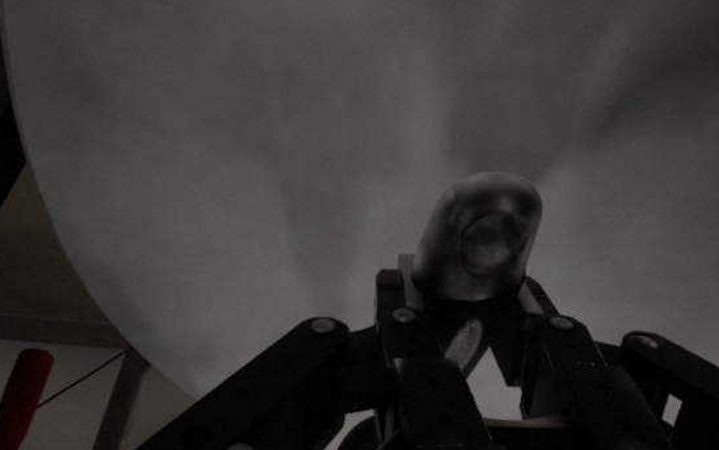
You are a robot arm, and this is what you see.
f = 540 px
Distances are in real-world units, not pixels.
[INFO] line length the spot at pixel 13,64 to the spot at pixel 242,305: 6.1 in
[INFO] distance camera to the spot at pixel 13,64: 6.8 in
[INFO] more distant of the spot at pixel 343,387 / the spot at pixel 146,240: the spot at pixel 146,240
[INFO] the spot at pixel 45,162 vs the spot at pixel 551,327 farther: the spot at pixel 45,162
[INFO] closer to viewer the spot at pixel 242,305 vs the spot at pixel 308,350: the spot at pixel 308,350
